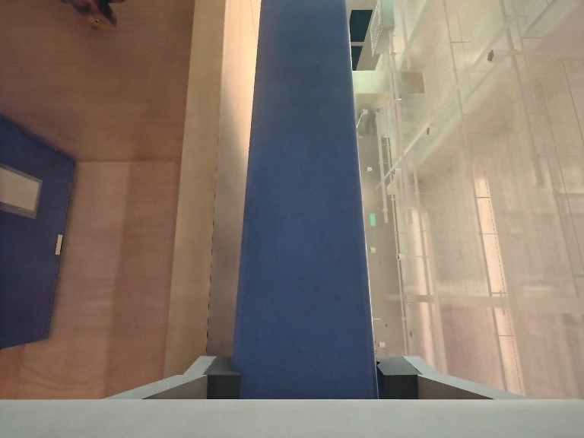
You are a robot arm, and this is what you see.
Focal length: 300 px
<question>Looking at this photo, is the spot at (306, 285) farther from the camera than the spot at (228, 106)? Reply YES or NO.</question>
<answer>NO</answer>
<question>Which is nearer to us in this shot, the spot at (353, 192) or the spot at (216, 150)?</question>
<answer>the spot at (353, 192)</answer>
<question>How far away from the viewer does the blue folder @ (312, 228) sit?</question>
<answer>0.092 m</answer>
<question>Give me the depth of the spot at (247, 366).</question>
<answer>0.077 m</answer>
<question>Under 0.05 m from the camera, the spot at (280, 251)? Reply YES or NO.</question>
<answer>NO</answer>
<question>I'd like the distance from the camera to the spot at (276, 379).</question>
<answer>0.076 m</answer>
